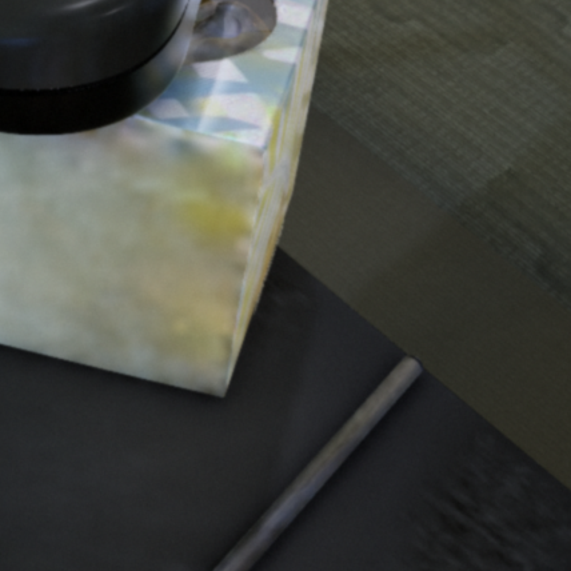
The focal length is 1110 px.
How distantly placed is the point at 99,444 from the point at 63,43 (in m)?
0.167

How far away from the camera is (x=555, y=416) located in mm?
1312

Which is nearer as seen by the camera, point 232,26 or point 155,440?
point 232,26

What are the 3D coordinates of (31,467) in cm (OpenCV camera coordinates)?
(-8.7, 6.3, 39.3)

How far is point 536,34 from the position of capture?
178.1cm

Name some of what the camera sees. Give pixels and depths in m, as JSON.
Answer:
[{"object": "black case", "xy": [24, 22], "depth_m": 0.279}]

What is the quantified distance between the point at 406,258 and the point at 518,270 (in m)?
0.151

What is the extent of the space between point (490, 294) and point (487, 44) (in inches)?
20.31

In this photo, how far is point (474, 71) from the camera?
1700 millimetres

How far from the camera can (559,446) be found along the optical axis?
4.223 ft

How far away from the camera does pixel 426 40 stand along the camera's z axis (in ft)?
5.687

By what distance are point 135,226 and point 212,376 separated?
78 mm

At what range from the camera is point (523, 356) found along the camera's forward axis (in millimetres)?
1363

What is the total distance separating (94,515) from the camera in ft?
1.259

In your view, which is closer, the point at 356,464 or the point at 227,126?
the point at 227,126

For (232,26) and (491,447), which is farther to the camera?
(491,447)

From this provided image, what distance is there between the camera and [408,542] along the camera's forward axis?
0.390 metres

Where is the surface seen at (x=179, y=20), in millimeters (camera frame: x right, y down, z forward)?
(-30, -74, 313)
